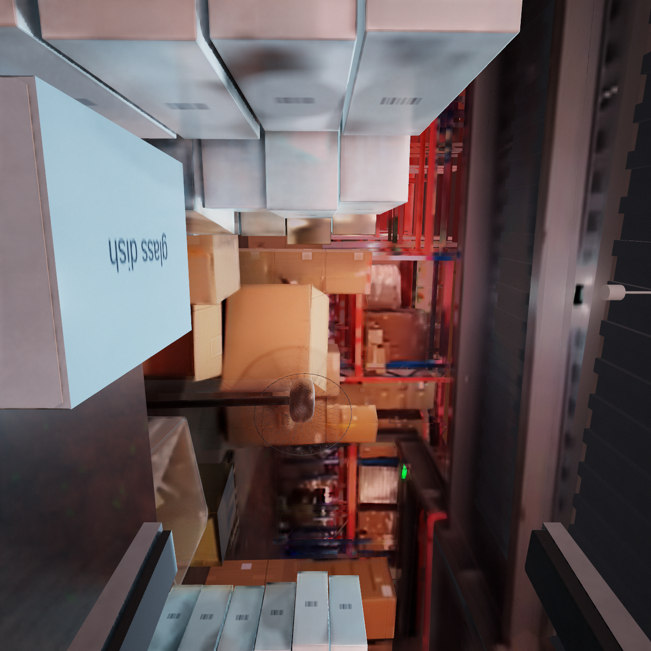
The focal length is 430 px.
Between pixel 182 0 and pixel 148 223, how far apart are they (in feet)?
0.465

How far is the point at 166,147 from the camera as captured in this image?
39.0 cm

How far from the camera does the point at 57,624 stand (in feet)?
2.031

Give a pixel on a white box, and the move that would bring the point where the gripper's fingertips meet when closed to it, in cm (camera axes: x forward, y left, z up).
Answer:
(308, 584), offset (76.9, 3.9, -46.7)

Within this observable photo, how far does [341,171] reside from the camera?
1.294ft

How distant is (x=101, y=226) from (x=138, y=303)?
0.194 feet

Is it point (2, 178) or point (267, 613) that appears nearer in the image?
point (2, 178)

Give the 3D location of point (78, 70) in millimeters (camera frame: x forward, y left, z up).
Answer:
(209, 119, 123)

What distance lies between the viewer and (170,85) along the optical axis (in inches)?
9.00

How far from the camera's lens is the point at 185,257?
1.195ft

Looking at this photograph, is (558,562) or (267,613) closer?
(558,562)

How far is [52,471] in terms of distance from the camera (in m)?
0.607

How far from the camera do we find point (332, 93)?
260 millimetres

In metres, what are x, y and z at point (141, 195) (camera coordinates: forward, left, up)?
(0.273, 0.116, 0.082)

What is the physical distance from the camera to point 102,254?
225mm

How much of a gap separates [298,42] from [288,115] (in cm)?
12.9

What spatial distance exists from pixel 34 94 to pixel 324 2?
4.86 inches

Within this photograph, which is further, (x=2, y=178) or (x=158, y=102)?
(x=158, y=102)
